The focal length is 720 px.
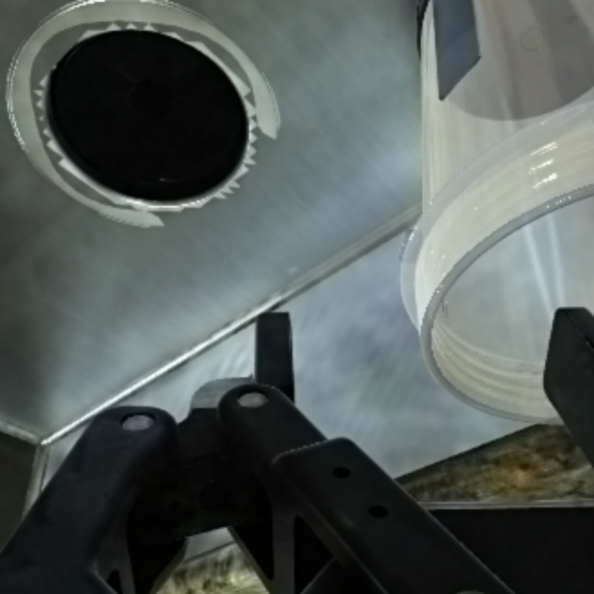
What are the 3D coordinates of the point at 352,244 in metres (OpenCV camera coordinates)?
(0.029, -0.025, 0.374)

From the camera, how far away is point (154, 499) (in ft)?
0.36

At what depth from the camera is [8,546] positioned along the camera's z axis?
0.09 meters

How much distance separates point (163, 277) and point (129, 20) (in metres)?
0.14

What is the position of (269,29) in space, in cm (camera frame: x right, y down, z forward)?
(-1.0, -10.2, 29.6)

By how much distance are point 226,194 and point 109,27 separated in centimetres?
9.0

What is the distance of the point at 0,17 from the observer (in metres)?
0.29

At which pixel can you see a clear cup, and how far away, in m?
(575, 147), 0.153 m

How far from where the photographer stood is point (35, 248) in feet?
1.25

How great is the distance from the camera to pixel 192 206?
0.36 metres

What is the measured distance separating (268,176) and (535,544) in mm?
277

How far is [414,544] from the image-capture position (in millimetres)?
79

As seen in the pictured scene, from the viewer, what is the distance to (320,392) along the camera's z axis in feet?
1.12

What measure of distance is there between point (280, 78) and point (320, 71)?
0.02 metres

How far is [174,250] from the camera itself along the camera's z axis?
383mm
